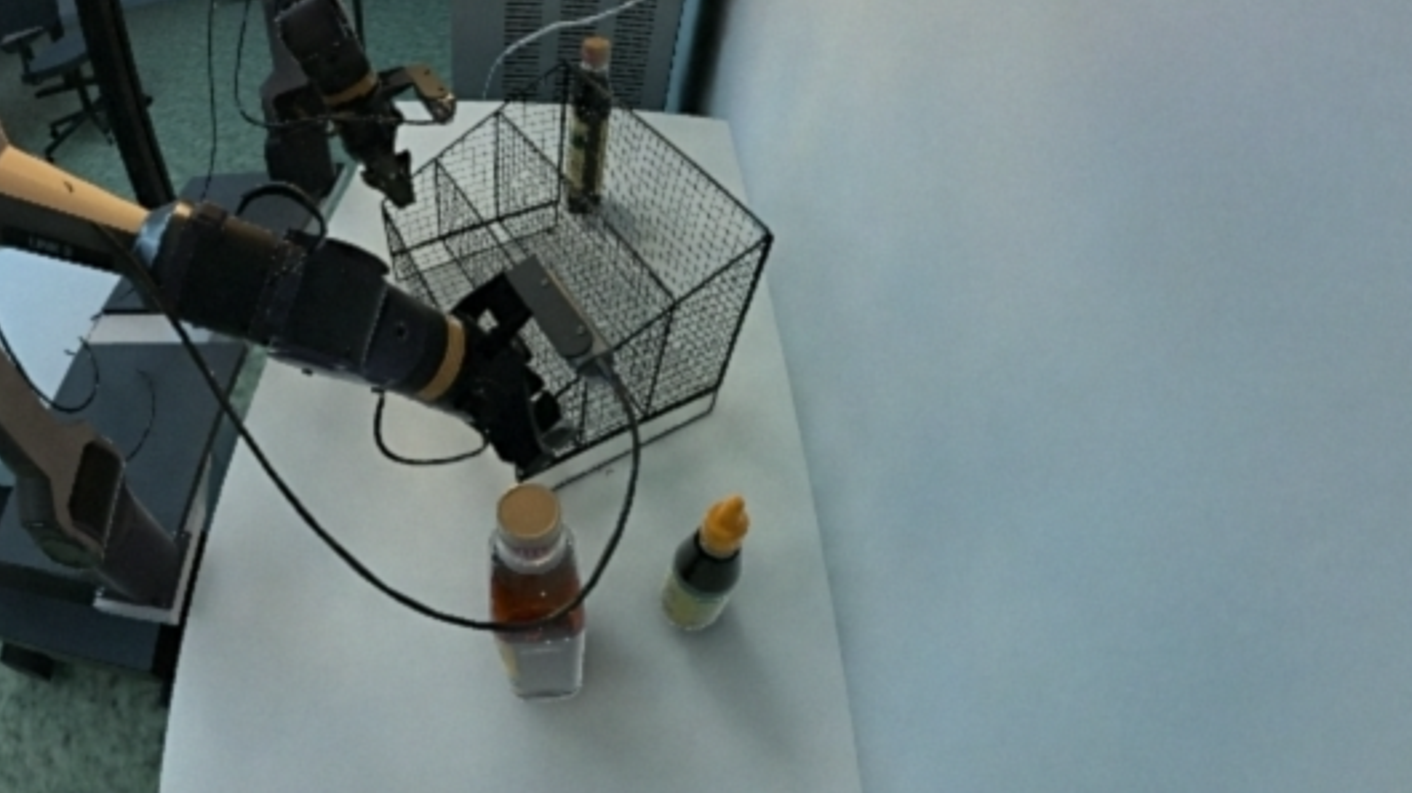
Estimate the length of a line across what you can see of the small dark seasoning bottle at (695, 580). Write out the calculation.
Real size ≈ 5.3 cm
Opposite edges: (667, 570), (731, 594)
Size in the image = √((731 − 667)² + (594 − 570)²) = 68 px
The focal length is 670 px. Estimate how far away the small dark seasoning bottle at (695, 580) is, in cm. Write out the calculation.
Depth = focal length × real size / size in the image = 670 × 5.3 / 68 = 52.2 cm
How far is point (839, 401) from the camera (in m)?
0.609
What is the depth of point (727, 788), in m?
0.480
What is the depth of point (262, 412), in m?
0.607
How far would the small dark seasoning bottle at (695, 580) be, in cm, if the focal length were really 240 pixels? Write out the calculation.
Depth = focal length × real size / size in the image = 240 × 5.3 / 68 = 18.7 cm
